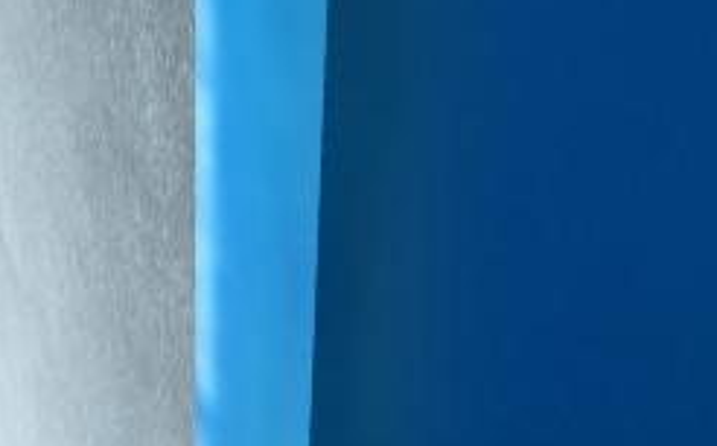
estimated depth of the point at (x=476, y=365)	5.5 centimetres.
the point at (x=563, y=301) depth estimate	5.3 centimetres.
the point at (x=505, y=173)-the point at (x=190, y=155) closer to camera	The point at (x=505, y=173).
